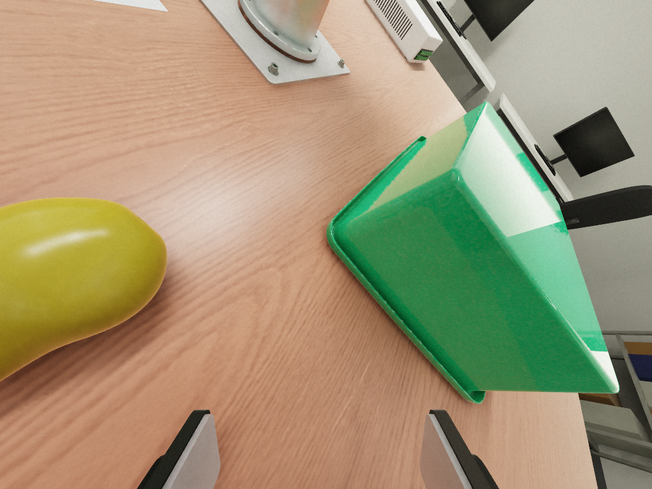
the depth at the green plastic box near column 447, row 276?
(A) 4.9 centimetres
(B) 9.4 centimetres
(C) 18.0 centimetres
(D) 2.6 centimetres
C
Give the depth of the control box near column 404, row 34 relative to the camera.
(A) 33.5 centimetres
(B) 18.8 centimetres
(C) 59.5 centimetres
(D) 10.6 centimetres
C
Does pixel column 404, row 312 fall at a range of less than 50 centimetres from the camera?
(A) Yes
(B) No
A
